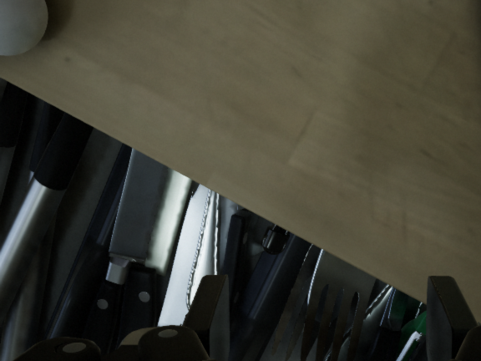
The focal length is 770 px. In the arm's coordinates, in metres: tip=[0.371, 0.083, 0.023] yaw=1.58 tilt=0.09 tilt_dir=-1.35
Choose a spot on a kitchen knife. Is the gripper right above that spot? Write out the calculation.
Kitchen knife: pixel (141, 195)
Where the gripper would land: (346, 220)
Gap right in the image ~ -0.133 m
Gap up in the image ~ -0.037 m, after correcting for the viewing angle (in raw pixels, the point is above the landing spot)
Image right, in the arm's axes = (cos(yaw), sin(yaw)) = (cos(1.58), sin(1.58)) = (-0.009, 1.000)
Image up, in the arm's axes = (-sin(yaw), cos(yaw)) = (-1.000, -0.009)
Move = gap right * image right + gap up * image up = -0.133 * (-0.009, 1.000) + (-0.037) * (-1.000, -0.009) = (0.038, -0.133) m
Target = tip + move = (0.371, 0.083) + (0.038, -0.133) = (0.409, -0.050) m
Distance to move = sqrt(0.038**2 + (-0.133)**2) = 0.138 m
Lined up (within 0.02 m)? 0.138 >= 0.02, so no
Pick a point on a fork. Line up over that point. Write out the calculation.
Fork: pixel (335, 280)
Where the gripper would land: (346, 220)
Gap right in the image ~ -0.016 m
Gap up in the image ~ -0.088 m
Image right, in the arm's axes = (cos(yaw), sin(yaw)) = (cos(1.58), sin(1.58)) = (-0.009, 1.000)
Image up, in the arm's axes = (-sin(yaw), cos(yaw)) = (-1.000, -0.009)
Move = gap right * image right + gap up * image up = -0.016 * (-0.009, 1.000) + (-0.088) * (-1.000, -0.009) = (0.088, -0.015) m
Target = tip + move = (0.371, 0.083) + (0.088, -0.015) = (0.459, 0.068) m
Distance to move = sqrt(0.088**2 + (-0.015)**2) = 0.089 m
Lined up already (within 0.02 m)? 0.089 >= 0.02, so no
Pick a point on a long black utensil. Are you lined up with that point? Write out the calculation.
Long black utensil: pixel (235, 259)
Where the gripper would land: (346, 220)
Gap right in the image ~ -0.076 m
Gap up in the image ~ -0.074 m
Image right, in the arm's axes = (cos(yaw), sin(yaw)) = (cos(1.58), sin(1.58)) = (-0.009, 1.000)
Image up, in the arm's axes = (-sin(yaw), cos(yaw)) = (-1.000, -0.009)
Move = gap right * image right + gap up * image up = -0.076 * (-0.009, 1.000) + (-0.074) * (-1.000, -0.009) = (0.075, -0.075) m
Target = tip + move = (0.371, 0.083) + (0.075, -0.075) = (0.446, 0.008) m
Distance to move = sqrt(0.075**2 + (-0.075)**2) = 0.106 m
Lined up (within 0.02 m)? 0.106 >= 0.02, so no
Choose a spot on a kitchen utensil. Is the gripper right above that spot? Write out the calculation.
Kitchen utensil: pixel (19, 254)
Where the gripper would land: (346, 220)
Gap right in the image ~ -0.201 m
Gap up in the image ~ -0.067 m
Image right, in the arm's axes = (cos(yaw), sin(yaw)) = (cos(1.58), sin(1.58)) = (-0.009, 1.000)
Image up, in the arm's axes = (-sin(yaw), cos(yaw)) = (-1.000, -0.009)
Move = gap right * image right + gap up * image up = -0.201 * (-0.009, 1.000) + (-0.067) * (-1.000, -0.009) = (0.069, -0.200) m
Target = tip + move = (0.371, 0.083) + (0.069, -0.200) = (0.440, -0.117) m
Distance to move = sqrt(0.069**2 + (-0.200)**2) = 0.212 m
Lined up (within 0.02 m)? 0.212 >= 0.02, so no
